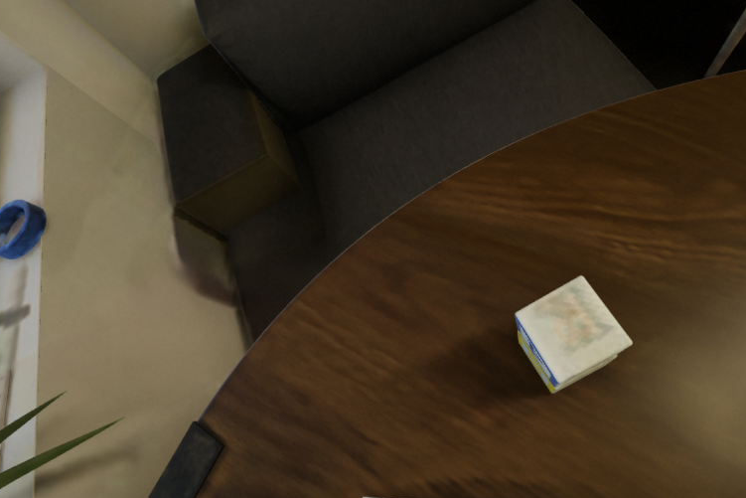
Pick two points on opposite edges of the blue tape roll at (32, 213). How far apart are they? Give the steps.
Physical size ≈ 9.8 cm
Opposite edges: (1, 257), (28, 201)
Size in pixels = √((28 - 1)² + (257 - 201)²) = 62 px
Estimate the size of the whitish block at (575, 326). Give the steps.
Physical size ≈ 3.2 cm
Opposite edges: (533, 353), (607, 308)
Size in pixels = √((607 - 533)² + (353 - 308)²) = 87 px
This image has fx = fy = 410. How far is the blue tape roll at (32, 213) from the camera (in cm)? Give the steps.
Depth = focal length × physical size / size in pixels = 410 × 9.8 / 62 = 64.8 cm
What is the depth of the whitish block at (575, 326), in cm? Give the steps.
Depth = focal length × physical size / size in pixels = 410 × 3.2 / 87 = 15.1 cm
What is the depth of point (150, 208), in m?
0.988
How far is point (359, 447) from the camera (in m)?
0.216
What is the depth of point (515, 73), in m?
1.070
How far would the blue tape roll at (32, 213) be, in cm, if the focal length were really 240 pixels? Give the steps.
Depth = focal length × physical size / size in pixels = 240 × 9.8 / 62 = 37.9 cm
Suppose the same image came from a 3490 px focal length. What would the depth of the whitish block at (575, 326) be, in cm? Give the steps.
Depth = focal length × physical size / size in pixels = 3490 × 3.2 / 87 = 128.4 cm
